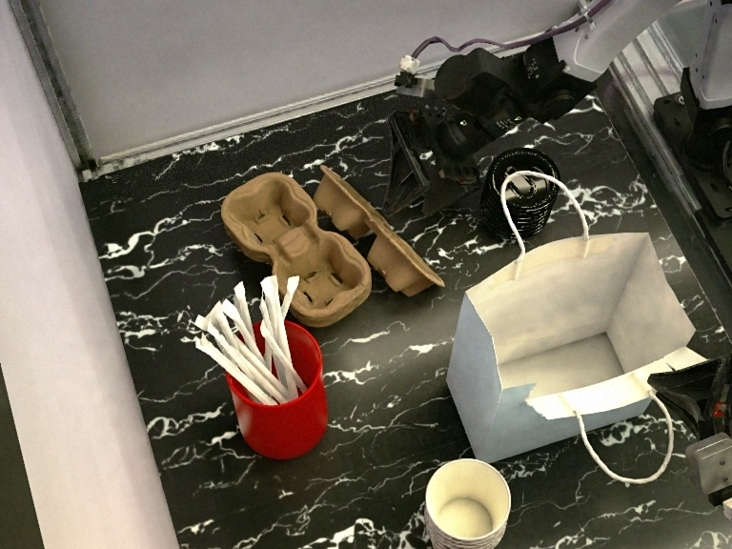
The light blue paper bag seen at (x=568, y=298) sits 4.7 feet from the camera.
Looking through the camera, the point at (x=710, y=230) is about 5.3 feet away.
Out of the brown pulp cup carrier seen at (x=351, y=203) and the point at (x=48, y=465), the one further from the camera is the brown pulp cup carrier seen at (x=351, y=203).
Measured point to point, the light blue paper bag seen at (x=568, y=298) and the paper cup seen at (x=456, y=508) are 0.9 feet apart.
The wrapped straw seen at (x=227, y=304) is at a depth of 4.4 feet.
